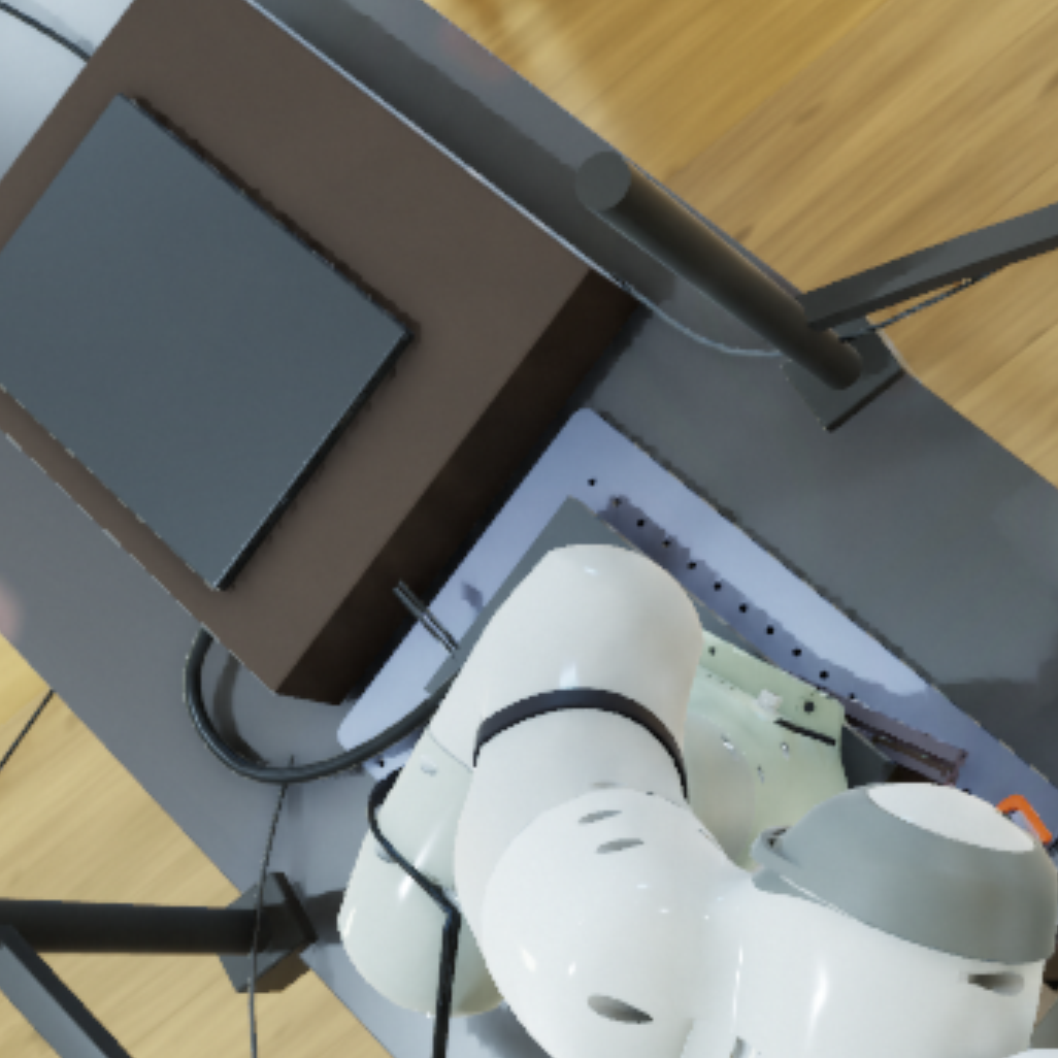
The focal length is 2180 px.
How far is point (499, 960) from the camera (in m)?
0.894
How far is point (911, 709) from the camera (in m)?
1.451
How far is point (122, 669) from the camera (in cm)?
168.4
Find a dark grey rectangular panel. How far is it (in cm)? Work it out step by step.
Position in the image: (116, 289)
Edge pixels: (76, 457), (275, 217)
Apparent size = sqrt((275 - 76)^2 + (457 - 217)^2) = 312 px
True size ≈ 23.1 cm
Distance from the camera = focal length * true size / apparent size = 2180 * 23.1 / 312 = 161.4 cm
